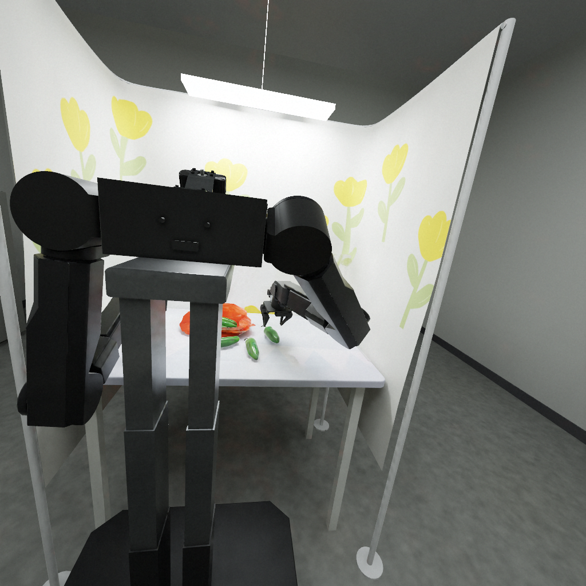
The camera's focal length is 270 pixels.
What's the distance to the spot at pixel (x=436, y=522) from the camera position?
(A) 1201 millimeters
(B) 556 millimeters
(A)
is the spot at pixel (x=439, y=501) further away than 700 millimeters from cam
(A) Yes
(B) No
(A)
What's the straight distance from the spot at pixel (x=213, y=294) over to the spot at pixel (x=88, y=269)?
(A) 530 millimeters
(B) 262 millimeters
(B)
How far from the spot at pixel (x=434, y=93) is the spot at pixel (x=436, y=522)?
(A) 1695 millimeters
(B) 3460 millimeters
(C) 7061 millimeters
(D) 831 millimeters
(A)
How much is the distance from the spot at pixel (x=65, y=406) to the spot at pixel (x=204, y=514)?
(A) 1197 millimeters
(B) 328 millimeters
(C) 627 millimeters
(B)
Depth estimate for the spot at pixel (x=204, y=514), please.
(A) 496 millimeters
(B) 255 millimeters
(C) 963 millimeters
(A)
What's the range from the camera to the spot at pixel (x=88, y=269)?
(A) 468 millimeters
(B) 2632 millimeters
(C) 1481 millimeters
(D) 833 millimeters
(A)
